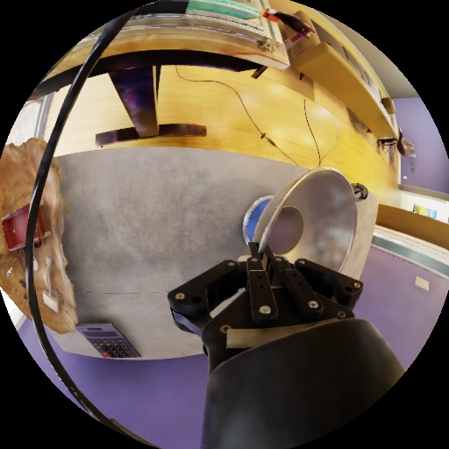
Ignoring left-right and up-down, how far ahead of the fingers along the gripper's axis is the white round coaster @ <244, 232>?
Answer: 0.088 m
